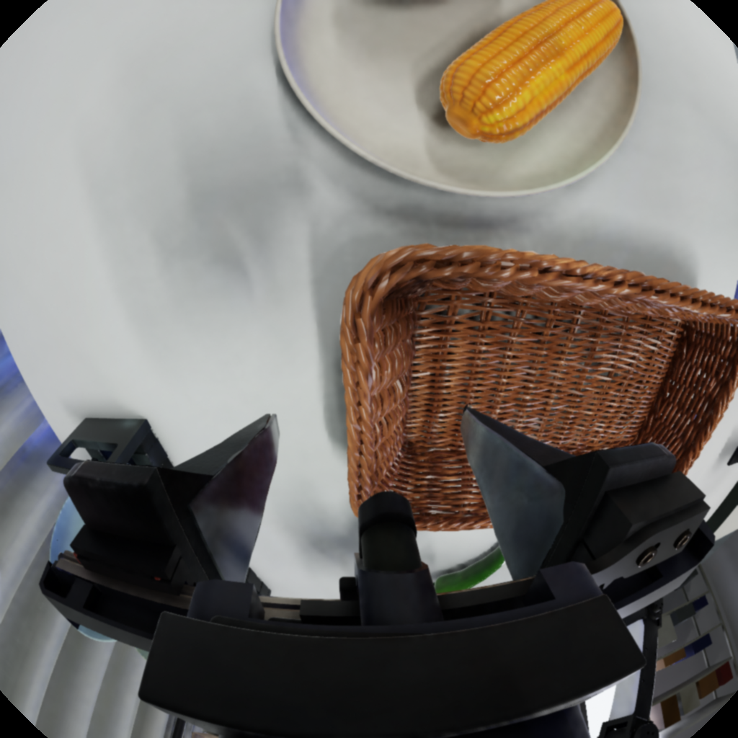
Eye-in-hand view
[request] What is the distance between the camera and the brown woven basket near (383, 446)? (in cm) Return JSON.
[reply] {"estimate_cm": 20.1}
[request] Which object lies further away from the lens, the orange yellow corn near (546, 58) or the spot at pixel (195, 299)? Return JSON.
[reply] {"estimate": "spot at pixel (195, 299)"}
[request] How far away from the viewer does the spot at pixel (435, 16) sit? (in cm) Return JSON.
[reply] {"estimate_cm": 10.6}
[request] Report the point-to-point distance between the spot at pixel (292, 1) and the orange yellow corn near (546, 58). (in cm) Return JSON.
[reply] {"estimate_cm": 12.7}
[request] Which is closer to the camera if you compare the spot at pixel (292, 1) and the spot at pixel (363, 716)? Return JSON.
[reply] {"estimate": "spot at pixel (363, 716)"}
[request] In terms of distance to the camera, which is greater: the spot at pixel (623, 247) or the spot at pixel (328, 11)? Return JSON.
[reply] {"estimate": "spot at pixel (623, 247)"}
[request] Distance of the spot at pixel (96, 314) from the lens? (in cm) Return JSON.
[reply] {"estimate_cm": 21.7}
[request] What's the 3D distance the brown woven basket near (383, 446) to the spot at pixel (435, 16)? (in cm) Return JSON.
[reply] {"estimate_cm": 25.4}
